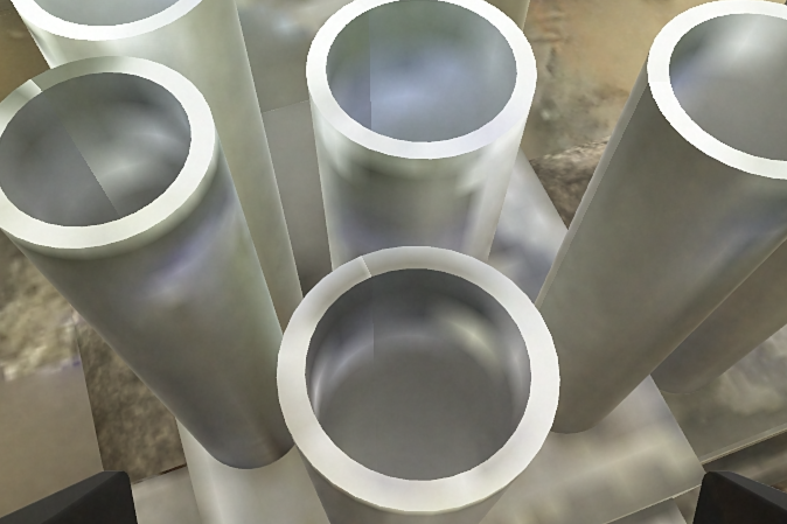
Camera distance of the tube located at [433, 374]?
approximately 6 inches
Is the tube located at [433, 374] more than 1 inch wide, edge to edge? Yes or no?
yes
